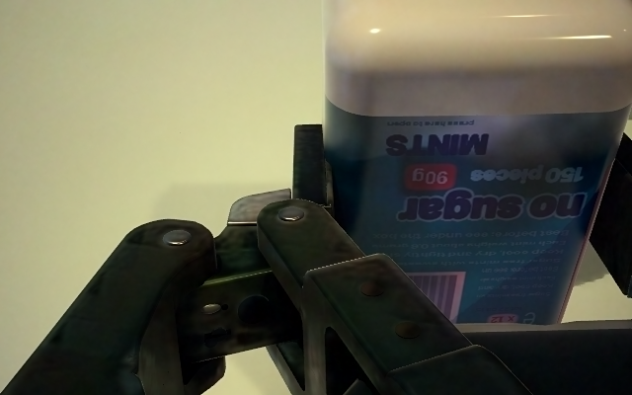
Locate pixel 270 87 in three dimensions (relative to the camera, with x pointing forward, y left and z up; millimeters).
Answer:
(317, 19, 46)

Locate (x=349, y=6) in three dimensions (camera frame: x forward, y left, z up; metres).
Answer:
(0.129, -0.006, 0.033)

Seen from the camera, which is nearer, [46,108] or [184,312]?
[184,312]

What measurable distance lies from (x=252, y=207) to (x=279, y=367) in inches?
1.11

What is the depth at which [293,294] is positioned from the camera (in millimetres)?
110

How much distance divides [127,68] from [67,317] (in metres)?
0.24

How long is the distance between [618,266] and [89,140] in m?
0.21

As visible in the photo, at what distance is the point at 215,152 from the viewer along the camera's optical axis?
0.29 metres

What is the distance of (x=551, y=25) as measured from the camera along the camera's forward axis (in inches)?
4.88

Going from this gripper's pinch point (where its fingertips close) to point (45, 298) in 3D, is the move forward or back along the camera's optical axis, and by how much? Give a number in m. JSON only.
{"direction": "forward", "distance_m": 0.080}

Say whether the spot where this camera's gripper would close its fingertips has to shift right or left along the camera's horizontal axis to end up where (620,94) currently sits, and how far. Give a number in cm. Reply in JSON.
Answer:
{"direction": "right", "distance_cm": 2.3}

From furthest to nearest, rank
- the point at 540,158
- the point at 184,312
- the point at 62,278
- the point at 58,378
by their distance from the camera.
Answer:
1. the point at 62,278
2. the point at 540,158
3. the point at 184,312
4. the point at 58,378

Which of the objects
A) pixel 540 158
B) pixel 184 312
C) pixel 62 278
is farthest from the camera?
pixel 62 278

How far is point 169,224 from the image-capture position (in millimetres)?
120

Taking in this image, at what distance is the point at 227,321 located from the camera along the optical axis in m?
0.12

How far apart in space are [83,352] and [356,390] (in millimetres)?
34

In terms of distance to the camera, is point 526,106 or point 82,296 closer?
point 82,296

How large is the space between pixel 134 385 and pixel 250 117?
225 millimetres

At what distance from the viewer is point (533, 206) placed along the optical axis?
14.5cm

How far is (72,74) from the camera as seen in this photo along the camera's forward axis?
32.1 centimetres

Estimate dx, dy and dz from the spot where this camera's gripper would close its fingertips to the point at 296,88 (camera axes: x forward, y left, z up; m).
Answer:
(0.146, 0.037, 0.037)

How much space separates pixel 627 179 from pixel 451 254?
0.04m

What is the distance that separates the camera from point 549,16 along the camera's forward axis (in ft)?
0.41

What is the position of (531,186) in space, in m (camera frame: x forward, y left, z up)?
(0.142, -0.041, 0.002)

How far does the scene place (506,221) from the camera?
0.485ft

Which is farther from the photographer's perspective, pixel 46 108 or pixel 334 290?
pixel 46 108

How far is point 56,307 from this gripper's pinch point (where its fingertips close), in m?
0.15
